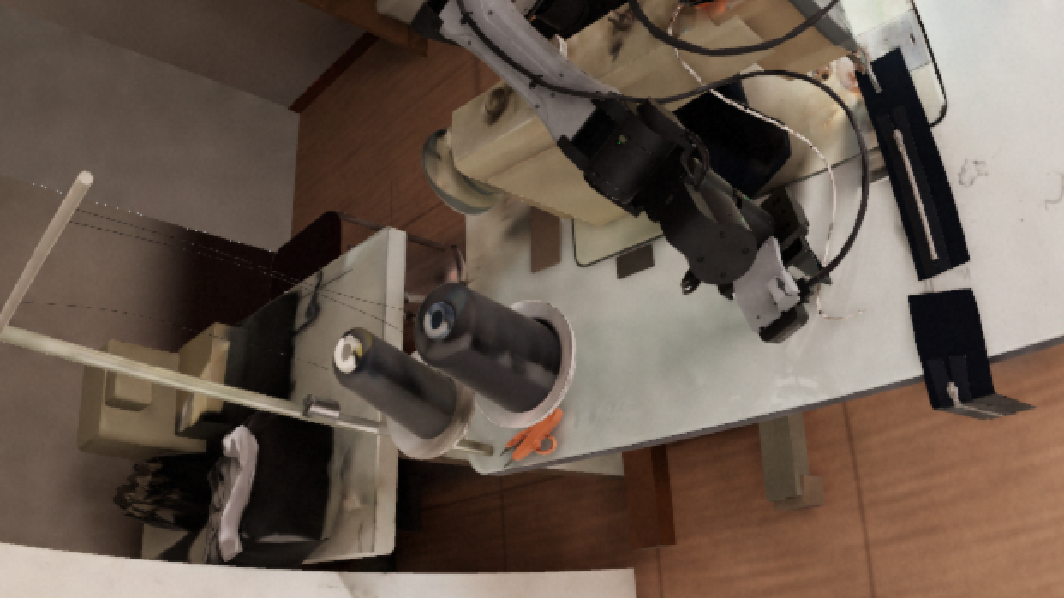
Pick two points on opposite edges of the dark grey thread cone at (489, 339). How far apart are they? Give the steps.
True span ≈ 8.3 cm
Endpoints: (466, 387), (506, 306)
Apparent span = sqrt((506 - 466)^2 + (387 - 306)^2) = 90 px
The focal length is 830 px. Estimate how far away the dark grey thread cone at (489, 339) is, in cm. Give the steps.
Distance = focal length * true span / apparent span = 830 * 8.3 / 90 = 76.5 cm
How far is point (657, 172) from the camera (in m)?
0.686
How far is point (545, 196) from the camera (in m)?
0.954
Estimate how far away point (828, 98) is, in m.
0.802
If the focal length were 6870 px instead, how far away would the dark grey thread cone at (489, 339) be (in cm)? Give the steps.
Distance = focal length * true span / apparent span = 6870 * 8.3 / 90 = 633.6 cm
